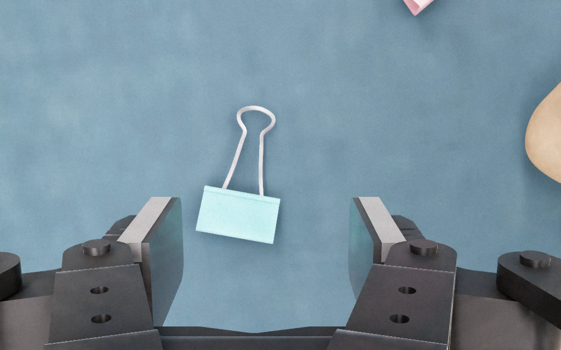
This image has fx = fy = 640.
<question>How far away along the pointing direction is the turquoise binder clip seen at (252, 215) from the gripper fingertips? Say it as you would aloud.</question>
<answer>Ninety-five millimetres</answer>
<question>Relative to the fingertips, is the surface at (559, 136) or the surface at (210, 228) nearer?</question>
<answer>The surface at (210, 228)</answer>
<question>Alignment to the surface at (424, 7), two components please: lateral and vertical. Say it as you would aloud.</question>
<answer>Right sixty-three millimetres, up fifty-eight millimetres</answer>
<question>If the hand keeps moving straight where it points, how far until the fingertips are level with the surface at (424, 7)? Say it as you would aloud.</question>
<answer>One hundred twenty millimetres</answer>
